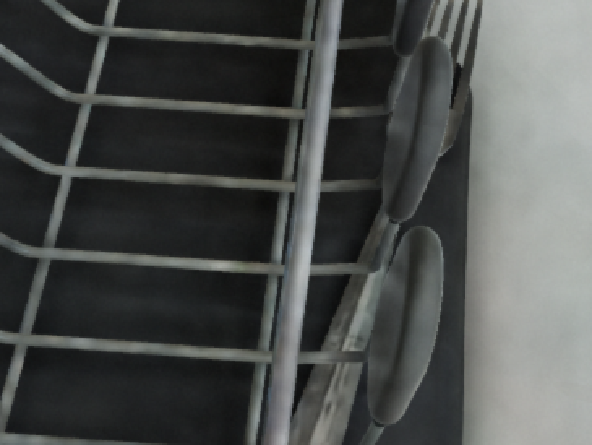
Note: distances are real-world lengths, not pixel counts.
Going straight from the spot at x=122, y=18 to the spot at x=587, y=345 covers 22.1 centimetres.
Straight-line distance, the spot at x=458, y=80 to the spot at x=130, y=111: 12.6 centimetres.
The vector from the spot at x=240, y=338 to the spot at x=28, y=419 has a length of 7.1 centimetres.
Between the spot at x=240, y=338 and the spot at x=122, y=18, the one more in the foreground is the spot at x=240, y=338.
In terms of distance to the camera, between the spot at x=458, y=80 and the spot at x=28, y=419 the larger belongs to the spot at x=458, y=80.
